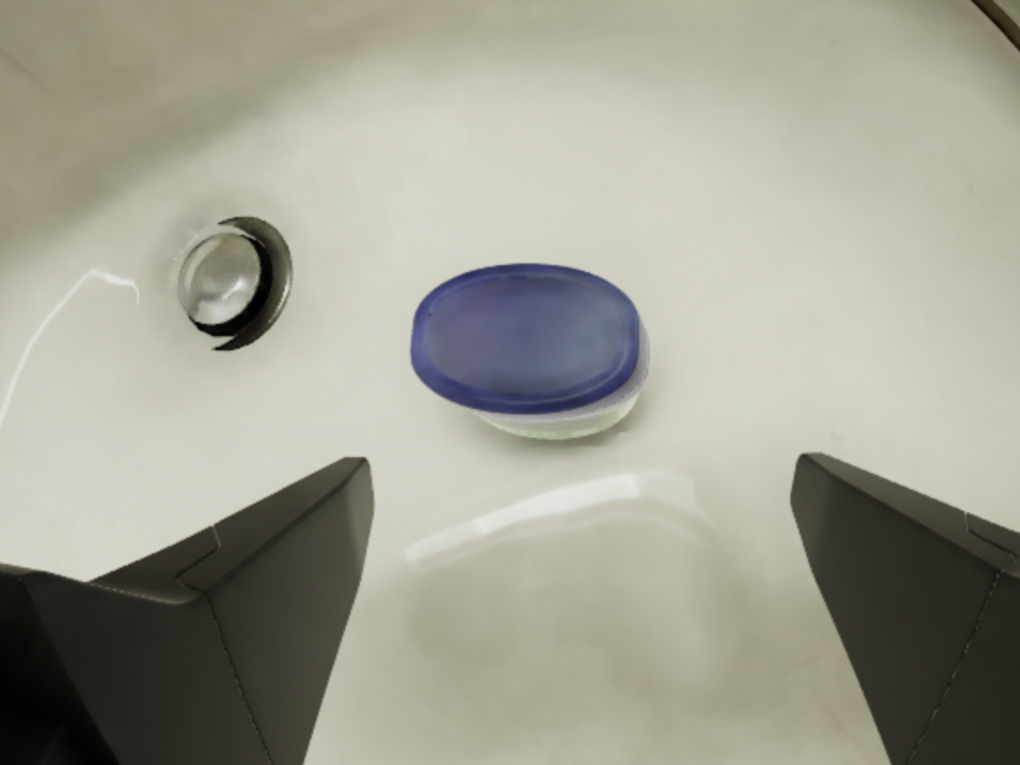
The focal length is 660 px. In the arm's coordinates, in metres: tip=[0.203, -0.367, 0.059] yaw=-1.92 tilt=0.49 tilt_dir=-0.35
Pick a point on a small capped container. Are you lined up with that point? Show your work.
Small capped container: at (502, 369)
Spot straight below the gripper: (565, 477)
Offset right in the picture ~ -0.016 m
Offset up in the picture ~ 0.025 m
Picture right, in the arm's axes = (cos(yaw), sin(yaw)) = (cos(-1.92), sin(-1.92)) = (-0.342, -0.940)
Picture up, in the arm's axes = (-sin(yaw), cos(yaw)) = (0.940, -0.342)
Move = offset right * picture right + offset up * picture up = -0.016 * (-0.342, -0.940) + 0.025 * (0.940, -0.342) = (0.029, 0.006) m
Target = tip + move = (0.203, -0.367) + (0.029, 0.006) = (0.232, -0.361) m
Length of the move = sqrt(0.029**2 + 0.006**2) = 0.030 m
Lined up (within 0.02 m)? 0.030 >= 0.02, so no
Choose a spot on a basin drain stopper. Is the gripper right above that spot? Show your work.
Basin drain stopper: at (203, 294)
Spot straight below the gripper: (565, 477)
Offset right in the picture ~ -0.128 m
Offset up in the picture ~ 0.063 m
Picture right, in the arm's axes = (cos(yaw), sin(yaw)) = (cos(-1.92), sin(-1.92)) = (-0.342, -0.940)
Picture up, in the arm's axes = (-sin(yaw), cos(yaw)) = (0.940, -0.342)
Move = offset right * picture right + offset up * picture up = -0.128 * (-0.342, -0.940) + 0.063 * (0.940, -0.342) = (0.103, 0.099) m
Target = tip + move = (0.203, -0.367) + (0.103, 0.099) = (0.306, -0.268) m
Length of the move = sqrt(0.103**2 + 0.099**2) = 0.143 m
Lined up (within 0.02 m)? 0.143 >= 0.02, so no
